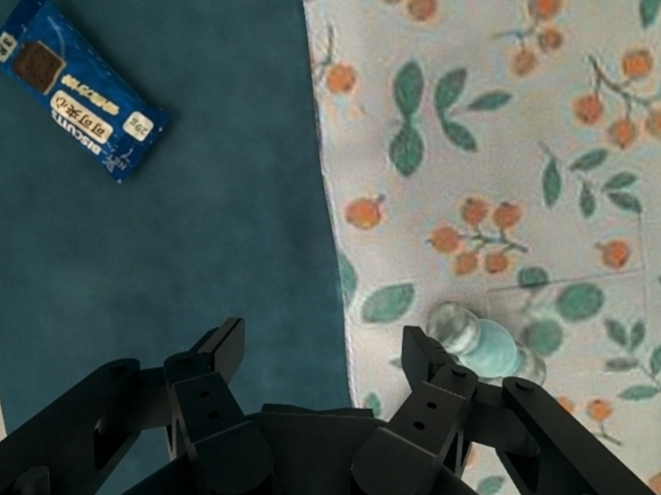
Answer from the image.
Which of the blue cookie packet at (x=127, y=134) and the spot at (x=63, y=358) is the camera farther from? Tell me briefly.
The spot at (x=63, y=358), by depth.
Need depth of the spot at (x=484, y=236) from the camera. Give it in cm. Tell me briefly.
About 21.8 centimeters from the camera.
Checking: how far is the spot at (x=181, y=88) from my camera right now (cm)? Tell me briefly.
20.5 centimeters, roughly.
The spot at (x=580, y=394) or the spot at (x=478, y=39), farther from camera? Tell me briefly.
Looks like the spot at (x=580, y=394).
Please compute the straight-line distance between the blue cookie packet at (x=127, y=134) and the spot at (x=484, y=236). Give it in cm. Answer in a sentence.
I get 26.3 centimeters.
What distance is the spot at (x=469, y=362) from the camera at (cm)? Answer in a sentence.
The spot at (x=469, y=362) sits about 20.1 centimeters away.
